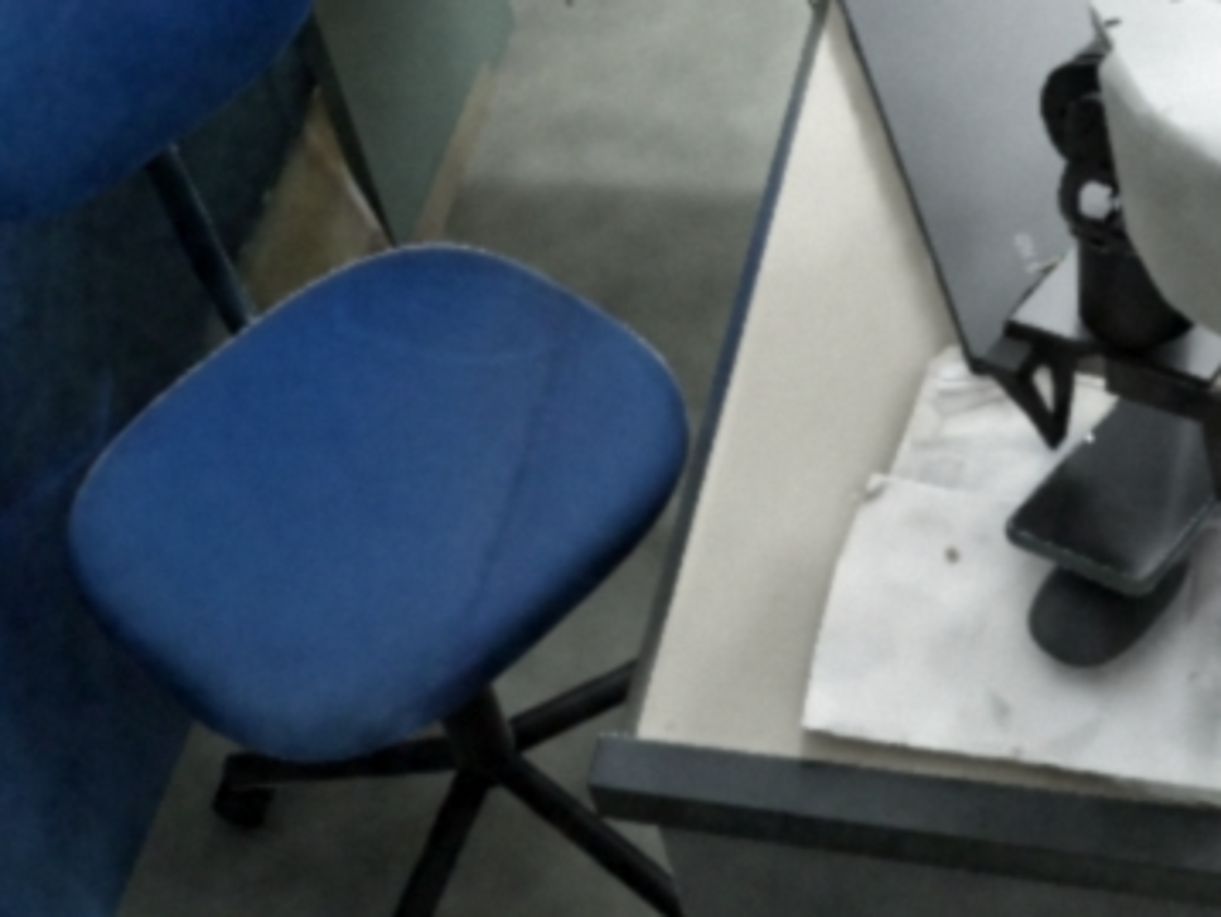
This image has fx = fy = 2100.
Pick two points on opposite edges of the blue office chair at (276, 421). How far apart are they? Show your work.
Actual size ≈ 39.5 cm
Endpoints: (65, 545), (535, 270)
Size in pixels = sqrt((535 - 65)^2 + (545 - 270)^2) = 545 px
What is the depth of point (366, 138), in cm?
213.7
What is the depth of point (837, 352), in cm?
117.4
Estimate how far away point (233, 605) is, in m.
1.41
